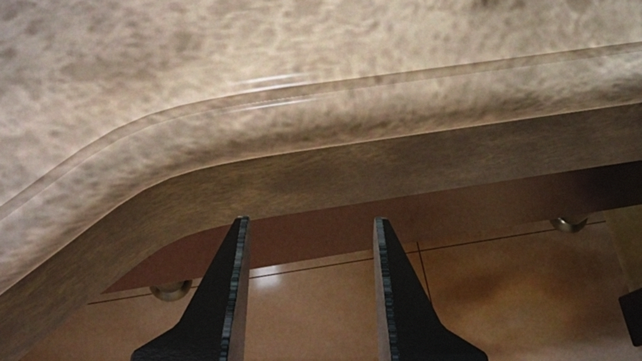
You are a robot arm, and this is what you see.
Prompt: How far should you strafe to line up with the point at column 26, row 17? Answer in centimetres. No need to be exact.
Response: For the point at column 26, row 17: 10 cm left.

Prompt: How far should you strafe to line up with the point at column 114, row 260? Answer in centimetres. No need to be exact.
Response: For the point at column 114, row 260: 12 cm left.

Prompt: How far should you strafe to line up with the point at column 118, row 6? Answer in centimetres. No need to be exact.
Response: For the point at column 118, row 6: 7 cm left.

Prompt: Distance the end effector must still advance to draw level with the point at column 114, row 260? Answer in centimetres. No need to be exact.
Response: About 19 cm, forward only.

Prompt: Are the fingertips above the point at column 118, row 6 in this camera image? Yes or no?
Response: No.

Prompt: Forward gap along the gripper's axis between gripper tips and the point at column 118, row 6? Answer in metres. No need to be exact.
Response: 0.15 m.

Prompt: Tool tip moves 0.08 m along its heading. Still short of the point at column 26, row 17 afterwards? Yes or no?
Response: Yes

